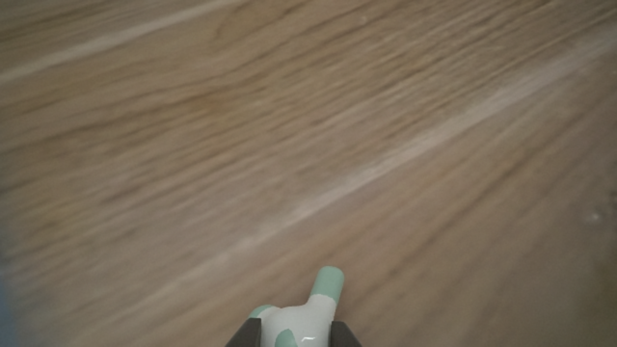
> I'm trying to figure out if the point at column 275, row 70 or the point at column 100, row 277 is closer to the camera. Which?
That would be the point at column 100, row 277.
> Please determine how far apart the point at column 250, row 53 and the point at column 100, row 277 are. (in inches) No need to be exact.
About 4 inches.
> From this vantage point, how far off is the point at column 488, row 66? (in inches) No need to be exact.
That's 8 inches.
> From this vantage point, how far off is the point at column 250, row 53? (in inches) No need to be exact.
Roughly 8 inches from the viewpoint.
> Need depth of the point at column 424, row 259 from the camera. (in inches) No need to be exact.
The point at column 424, row 259 sits about 6 inches away.
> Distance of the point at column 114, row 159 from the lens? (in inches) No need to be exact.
Roughly 7 inches.
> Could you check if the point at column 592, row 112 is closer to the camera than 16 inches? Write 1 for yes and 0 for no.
1
